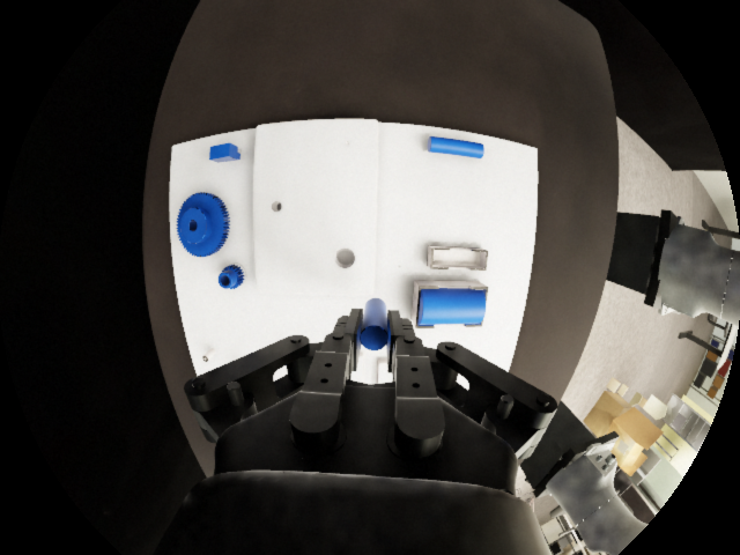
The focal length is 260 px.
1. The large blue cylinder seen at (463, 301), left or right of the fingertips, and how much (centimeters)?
7.3 cm right
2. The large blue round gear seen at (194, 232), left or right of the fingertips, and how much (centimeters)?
16.6 cm left
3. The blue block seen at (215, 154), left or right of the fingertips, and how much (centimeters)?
13.7 cm left
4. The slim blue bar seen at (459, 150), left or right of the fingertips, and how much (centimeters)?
7.1 cm right
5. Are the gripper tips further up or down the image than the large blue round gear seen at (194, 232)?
down
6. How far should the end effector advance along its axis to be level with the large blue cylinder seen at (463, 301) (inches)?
2.3 in
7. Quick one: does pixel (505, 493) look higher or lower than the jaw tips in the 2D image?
lower
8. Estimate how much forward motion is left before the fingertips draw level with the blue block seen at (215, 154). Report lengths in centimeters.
4.9 cm
